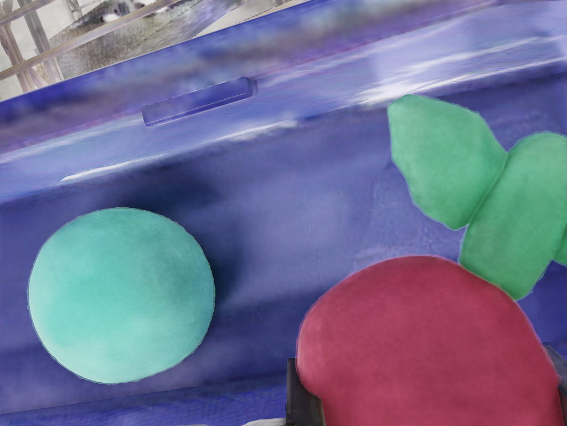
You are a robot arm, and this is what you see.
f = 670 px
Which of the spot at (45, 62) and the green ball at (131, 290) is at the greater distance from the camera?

The spot at (45, 62).

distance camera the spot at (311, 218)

26.0 cm.

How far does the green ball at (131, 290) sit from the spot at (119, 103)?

10.6 cm.

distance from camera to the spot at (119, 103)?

13.2 cm.

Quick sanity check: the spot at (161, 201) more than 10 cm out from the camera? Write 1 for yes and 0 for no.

1

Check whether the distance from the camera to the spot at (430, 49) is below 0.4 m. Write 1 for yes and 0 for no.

1

